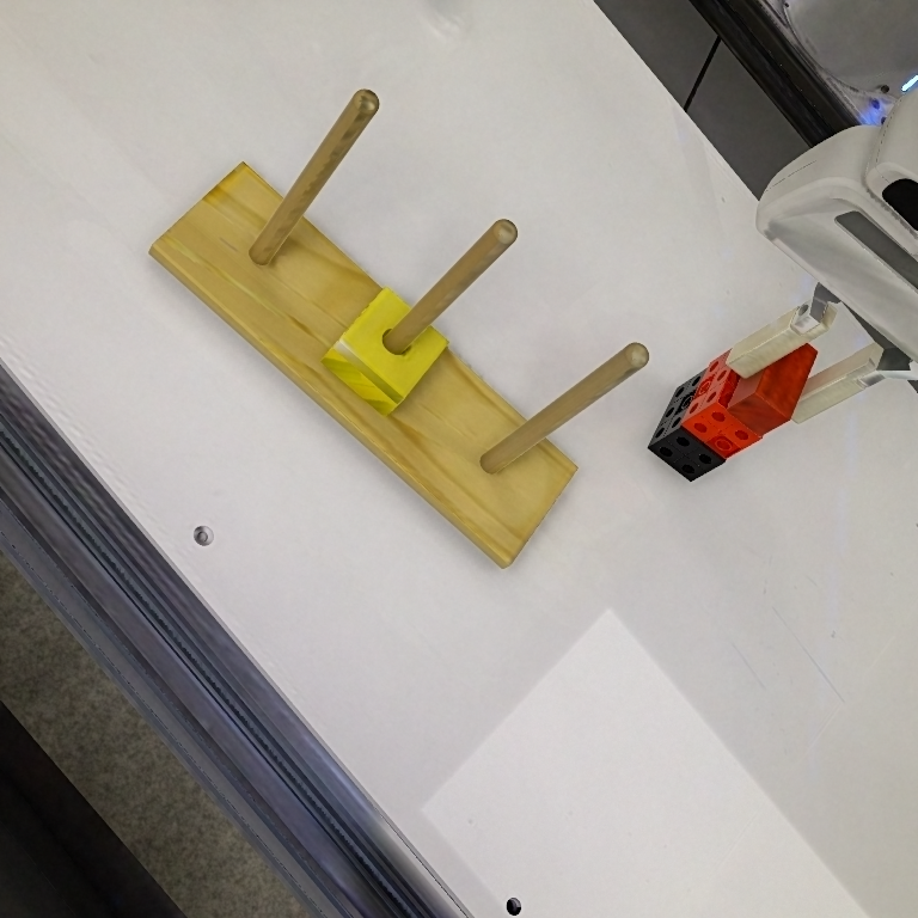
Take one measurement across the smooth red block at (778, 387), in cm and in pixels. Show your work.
Real size ~ 3.2 cm
Endpoints: (751, 375), (799, 397)
Size in pixels = sqrt((799 - 751)**2 + (397 - 375)**2) = 53 px
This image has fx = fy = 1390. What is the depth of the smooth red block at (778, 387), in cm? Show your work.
Depth = focal length * real size / size in pixels = 1390 * 3.2 / 53 = 83.9 cm
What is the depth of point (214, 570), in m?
0.755
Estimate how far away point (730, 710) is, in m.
0.877
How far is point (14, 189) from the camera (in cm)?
78.0
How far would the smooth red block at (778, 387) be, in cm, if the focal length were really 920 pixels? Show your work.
Depth = focal length * real size / size in pixels = 920 * 3.2 / 53 = 55.5 cm
